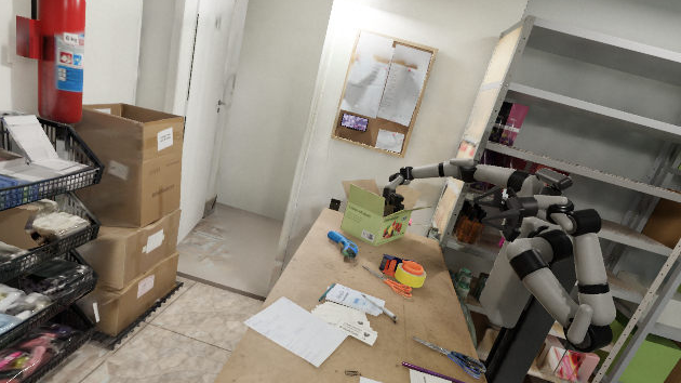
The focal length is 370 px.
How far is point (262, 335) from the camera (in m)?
0.840
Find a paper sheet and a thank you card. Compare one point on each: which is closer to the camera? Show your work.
Paper sheet: at (308, 333), depth ≈ 88.3 cm
Thank you card: at (345, 292), depth ≈ 110.2 cm
Compare the depths: 88.3 < 110.2
Answer: paper sheet
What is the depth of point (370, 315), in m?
1.036
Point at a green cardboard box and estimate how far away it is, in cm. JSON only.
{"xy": [359, 212], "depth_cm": 155.6}
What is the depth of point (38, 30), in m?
1.503
